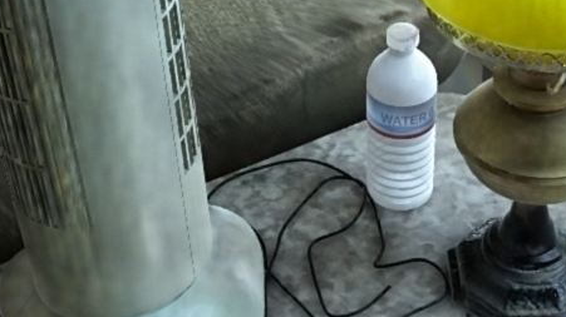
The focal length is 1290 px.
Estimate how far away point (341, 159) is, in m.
1.321
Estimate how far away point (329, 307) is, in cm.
115.7
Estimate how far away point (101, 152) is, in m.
0.954
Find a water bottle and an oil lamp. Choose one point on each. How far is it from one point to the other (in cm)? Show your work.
Water bottle: at (405, 168), depth ~ 121.5 cm
Oil lamp: at (544, 161), depth ~ 101.3 cm
Gap in the image plane ~ 8.0 cm
Depth gap = 121.5 - 101.3 = 20.2 cm
Distance = sqrt(gap in the image plane**2 + depth gap**2) = sqrt(8.0**2 + 20.2**2) = 21.7 cm
